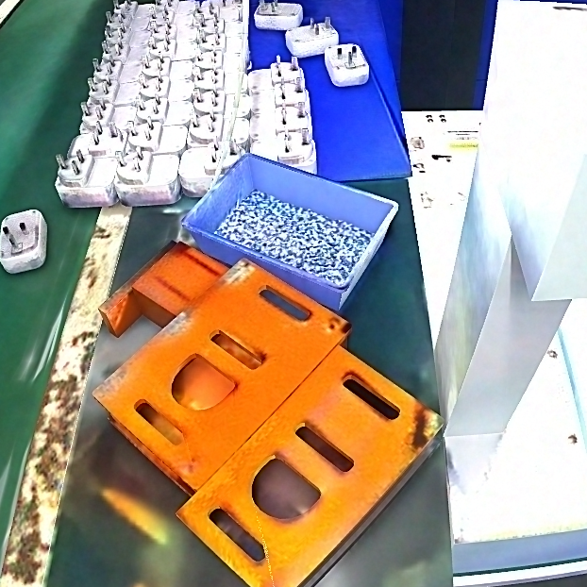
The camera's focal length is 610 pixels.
Which is closest to the camera between the white electrical adapter at pixel (343, 72) and the blue bin at pixel (292, 180)? The blue bin.
Which is closest to the camera between the orange fixture plates at pixel (226, 393) and the spot at pixel (332, 533)? The spot at pixel (332, 533).
Which is closest to the camera between the spot at pixel (558, 54) and the spot at pixel (413, 102)? The spot at pixel (558, 54).
Which is closest to the camera between the spot at pixel (241, 61) and the spot at pixel (349, 231)? The spot at pixel (241, 61).
Which is closest to the camera between the spot at pixel (303, 384) and the spot at pixel (322, 98)? The spot at pixel (303, 384).
Determine the distance from the blue bin at pixel (292, 180) to the orange fixture plates at pixel (226, 393). Answer in centimetres. A rough figure will do. Say it as you would aloud. Twenty-six centimetres.
Estimate how far the white electrical adapter at pixel (343, 72) lies from the spot at pixel (349, 231) in the physical scene. Answer in centimetres. A rough figure will do. Say it as you would aloud. Thirty centimetres.
Roughly how far is the spot at pixel (558, 54) from the spot at pixel (241, 61) in the actual scene, in centimetres? A rough figure will do. Say it as you would aloud. Thirty-seven centimetres.
